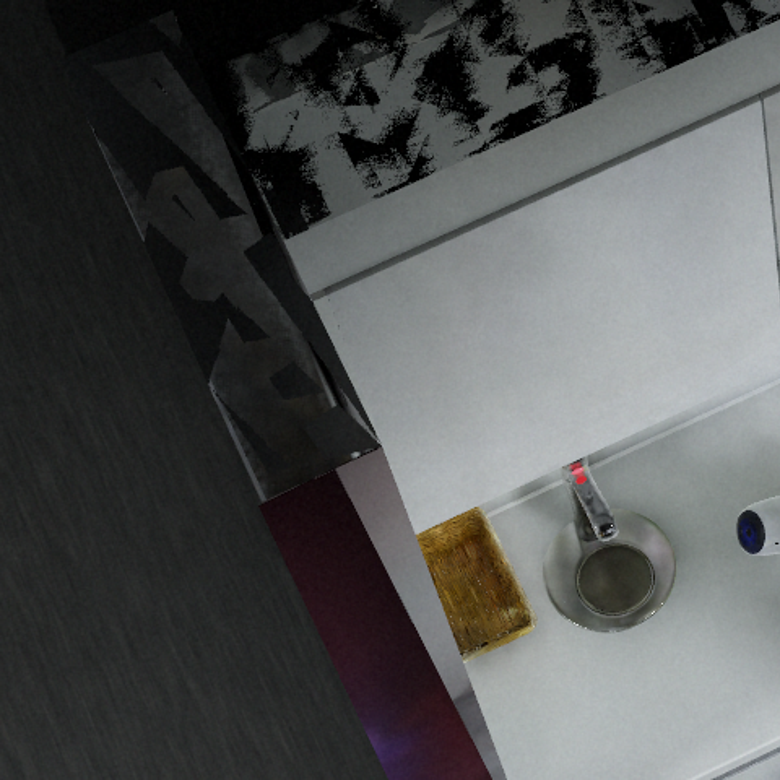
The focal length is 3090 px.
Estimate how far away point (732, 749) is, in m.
4.934
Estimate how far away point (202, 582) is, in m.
6.149
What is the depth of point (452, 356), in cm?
407.2
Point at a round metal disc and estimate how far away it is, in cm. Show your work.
Pixel: (619, 579)
Endpoints: (590, 604), (640, 554)
Apparent size = √((640 - 590)² + (604 - 554)²) = 71 px
True size ≈ 11.9 cm
Depth = focal length × true size / apparent size = 3090 × 11.9 / 71 = 517.9 cm
